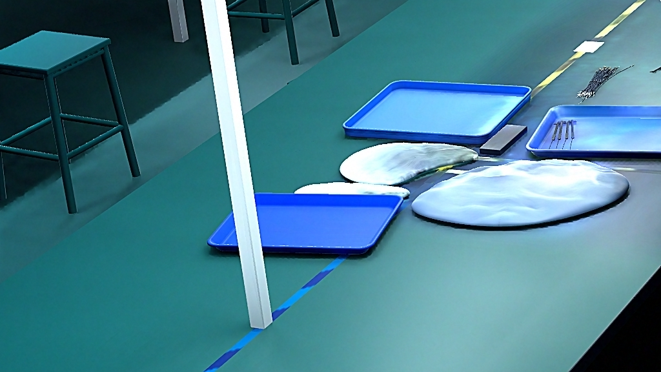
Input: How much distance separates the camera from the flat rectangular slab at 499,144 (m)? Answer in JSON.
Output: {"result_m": 4.32}
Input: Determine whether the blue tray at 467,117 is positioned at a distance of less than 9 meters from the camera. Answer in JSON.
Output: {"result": true}
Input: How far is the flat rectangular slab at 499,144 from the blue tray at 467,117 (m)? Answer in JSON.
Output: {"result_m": 0.21}
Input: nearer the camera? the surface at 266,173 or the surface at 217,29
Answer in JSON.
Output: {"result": "surface at 217,29"}
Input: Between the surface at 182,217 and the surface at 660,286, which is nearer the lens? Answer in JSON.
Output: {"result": "surface at 182,217"}
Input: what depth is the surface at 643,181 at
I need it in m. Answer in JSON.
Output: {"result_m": 4.09}
